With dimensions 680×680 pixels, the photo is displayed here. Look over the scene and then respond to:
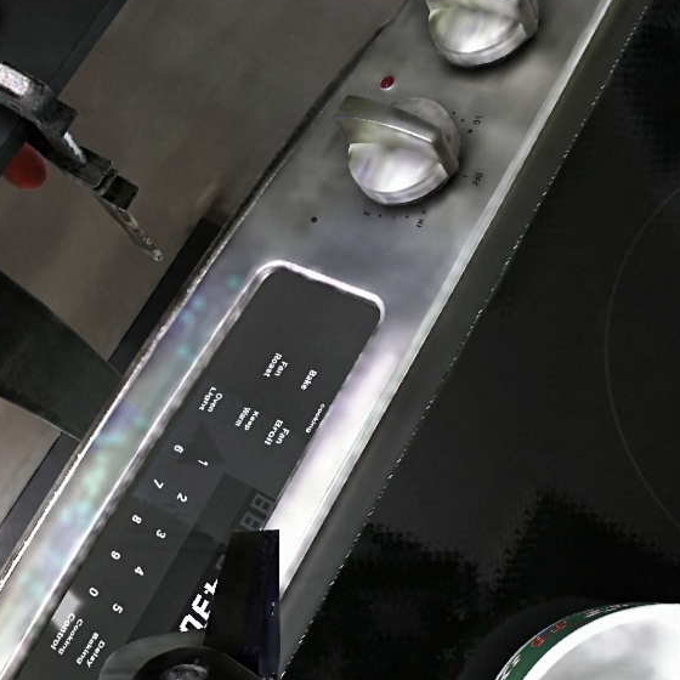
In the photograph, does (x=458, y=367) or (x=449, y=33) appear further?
(x=449, y=33)

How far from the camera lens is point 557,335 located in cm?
42.5

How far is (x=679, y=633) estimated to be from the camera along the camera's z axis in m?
0.367

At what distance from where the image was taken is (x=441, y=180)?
444mm

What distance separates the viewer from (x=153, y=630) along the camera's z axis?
42.3cm

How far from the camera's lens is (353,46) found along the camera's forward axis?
1477mm

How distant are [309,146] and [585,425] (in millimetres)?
194

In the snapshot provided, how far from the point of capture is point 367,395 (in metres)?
0.420

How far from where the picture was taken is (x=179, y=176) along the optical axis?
1.433 meters

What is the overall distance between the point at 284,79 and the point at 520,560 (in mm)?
1171

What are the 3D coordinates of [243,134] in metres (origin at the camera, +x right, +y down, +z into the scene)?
(-0.138, -0.296, 1.447)

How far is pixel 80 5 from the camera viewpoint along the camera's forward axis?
50.5 centimetres

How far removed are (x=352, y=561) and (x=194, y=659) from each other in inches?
11.71

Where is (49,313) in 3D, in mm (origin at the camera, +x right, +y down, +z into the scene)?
(-238, -21, 833)

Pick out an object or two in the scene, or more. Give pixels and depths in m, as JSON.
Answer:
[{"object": "stove knob", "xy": [419, 154], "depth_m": 0.440}]

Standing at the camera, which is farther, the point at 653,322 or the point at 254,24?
the point at 254,24

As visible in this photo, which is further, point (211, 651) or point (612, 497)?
point (612, 497)

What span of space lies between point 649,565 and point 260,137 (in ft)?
3.726
